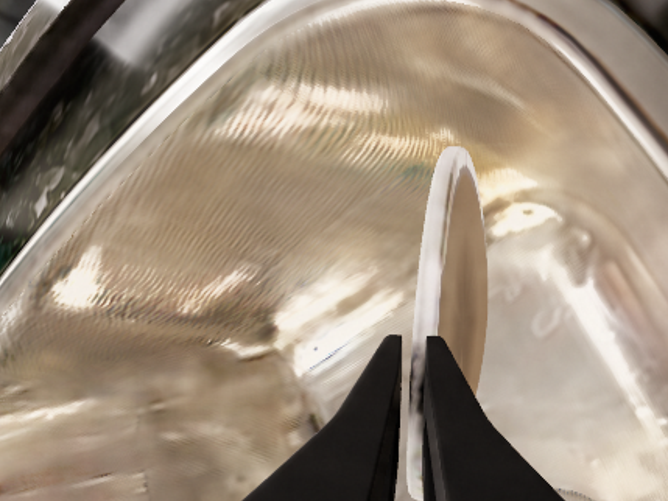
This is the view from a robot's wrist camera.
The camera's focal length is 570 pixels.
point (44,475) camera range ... 12.7 in
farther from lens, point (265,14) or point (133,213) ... Point (133,213)
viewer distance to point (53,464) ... 12.9 in
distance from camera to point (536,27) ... 5.1 in
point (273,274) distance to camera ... 12.5 in
